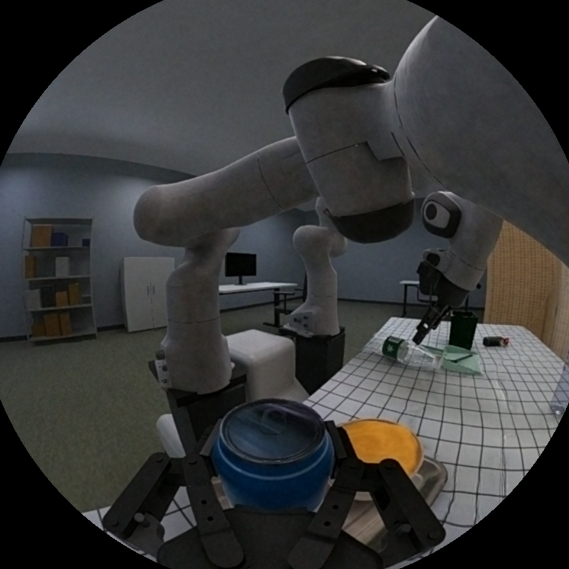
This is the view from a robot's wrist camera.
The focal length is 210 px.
1. So how far is the dark green open box @ [459, 329] from the clear bottle @ [420, 355]? Measure in cm.
23 centimetres
2. Which of the two, the dark green open box @ [459, 329] or the clear bottle @ [420, 355], is further from the camera?
the dark green open box
3. closer one? the spot at pixel [321, 311] / the spot at pixel [222, 423]
the spot at pixel [222, 423]
4. depth from camera for the spot at pixel [362, 359]
Measure in cm.
53 centimetres
5. In three-dimensional space, how far apart are the spot at pixel [321, 311] and the spot at pixel [200, 205]? Measure in cm.
55 centimetres
6. Which one is farther, camera-wise: the spot at pixel [200, 205] or the spot at pixel [360, 490]?
the spot at pixel [200, 205]
7. The spot at pixel [216, 187] from the spot at pixel [362, 359], distance? Measure in cm.
54 centimetres
